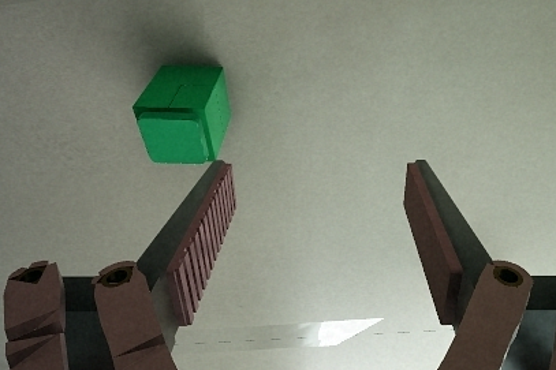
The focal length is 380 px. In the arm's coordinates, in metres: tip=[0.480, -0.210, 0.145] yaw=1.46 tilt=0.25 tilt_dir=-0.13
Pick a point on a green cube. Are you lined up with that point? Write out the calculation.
Green cube: pixel (193, 114)
Going straight down, the gripper lands at: (323, 87)
Error right in the image ≈ -0.056 m
Error up in the image ≈ 0.010 m (as if seen from straight overhead; perspective puts the point's pixel below the landing spot)
Image right, in the arm's axes = (cos(yaw), sin(yaw)) = (cos(1.46), sin(1.46)) = (0.111, 0.994)
Image up, in the arm's axes = (-sin(yaw), cos(yaw)) = (-0.994, 0.111)
Move = error right × image right + error up × image up = -0.056 × (0.111, 0.994) + 0.010 × (-0.994, 0.111) = (-0.016, -0.055) m
Target = tip + move = (0.480, -0.210) + (-0.016, -0.055) = (0.464, -0.265) m
Distance to move = √((-0.016)² + (-0.055)²) = 0.057 m
Lined up (within 0.02 m)? 0.057 ≥ 0.02, so no
